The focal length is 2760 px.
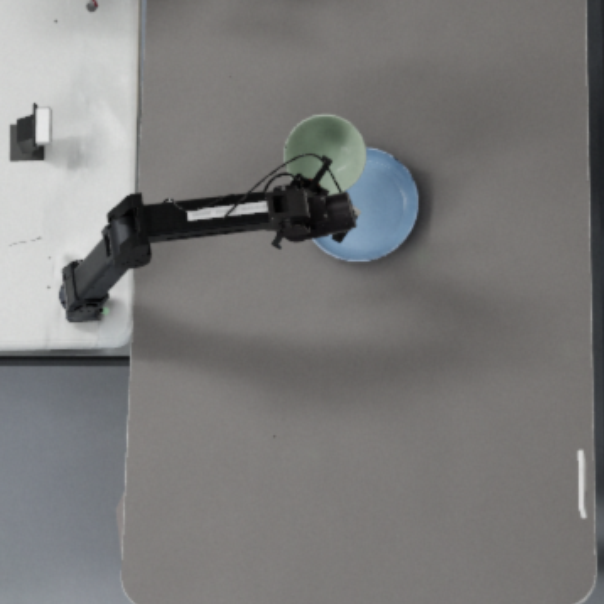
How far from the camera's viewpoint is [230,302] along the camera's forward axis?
4.606 meters

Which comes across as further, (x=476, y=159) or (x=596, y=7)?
(x=596, y=7)

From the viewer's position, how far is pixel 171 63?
4.726 meters

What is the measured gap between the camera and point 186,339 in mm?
4601

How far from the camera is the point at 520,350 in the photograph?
4.516 m

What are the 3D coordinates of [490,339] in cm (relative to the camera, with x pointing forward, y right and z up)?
(452.8, 30.8, -6.2)

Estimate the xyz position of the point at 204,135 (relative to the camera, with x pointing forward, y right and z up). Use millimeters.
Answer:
(4685, -165, 282)

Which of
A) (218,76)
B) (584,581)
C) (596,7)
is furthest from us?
(596,7)

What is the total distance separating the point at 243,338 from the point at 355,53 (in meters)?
0.526

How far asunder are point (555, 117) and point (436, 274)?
13.13 inches

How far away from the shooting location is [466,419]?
4501 mm

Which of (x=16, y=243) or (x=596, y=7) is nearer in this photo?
(x=16, y=243)

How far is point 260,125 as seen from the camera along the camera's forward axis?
4.675 meters

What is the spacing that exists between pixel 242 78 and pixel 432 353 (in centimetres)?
58.6

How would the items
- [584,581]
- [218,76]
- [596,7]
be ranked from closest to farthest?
1. [584,581]
2. [218,76]
3. [596,7]

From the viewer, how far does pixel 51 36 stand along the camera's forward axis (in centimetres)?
476.3

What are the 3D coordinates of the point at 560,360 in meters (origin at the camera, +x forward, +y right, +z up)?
(4.502, 0.422, -0.095)

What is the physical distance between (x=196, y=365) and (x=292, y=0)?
654 mm

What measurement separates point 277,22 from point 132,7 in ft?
0.840

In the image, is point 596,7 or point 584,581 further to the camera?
point 596,7

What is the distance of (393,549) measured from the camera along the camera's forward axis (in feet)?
14.652

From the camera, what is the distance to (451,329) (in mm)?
4541

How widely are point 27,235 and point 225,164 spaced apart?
35.5cm
